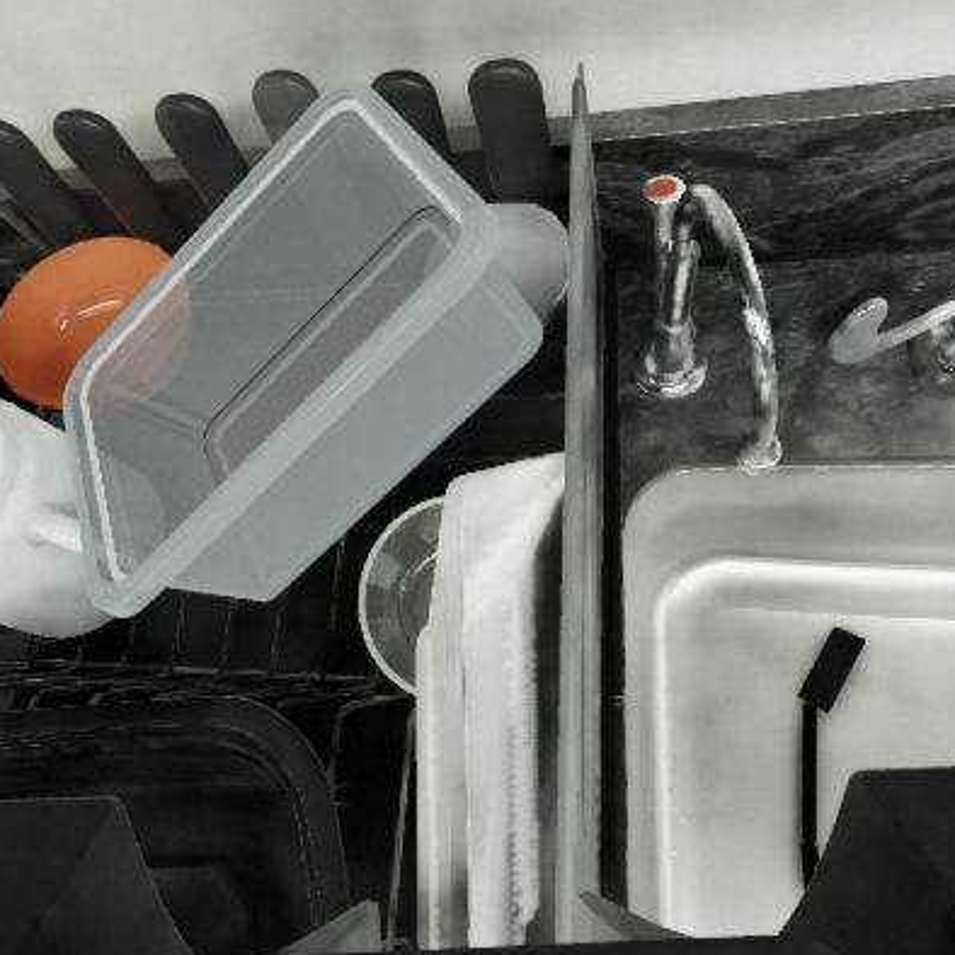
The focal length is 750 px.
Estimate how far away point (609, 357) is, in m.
0.36
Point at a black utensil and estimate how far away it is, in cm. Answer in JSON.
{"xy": [842, 662], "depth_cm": 45.3}
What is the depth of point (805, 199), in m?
0.37
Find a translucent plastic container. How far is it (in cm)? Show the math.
Pixel: (435, 359)
Edge pixels: (82, 555), (468, 186)
Size in pixels = √((468 − 82)² + (555 − 186)²) = 534 px
Actual size ≈ 17.9 cm
Distance = focal length × actual size / size in pixels = 750 × 17.9 / 534 = 25.1 cm
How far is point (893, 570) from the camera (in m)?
0.47
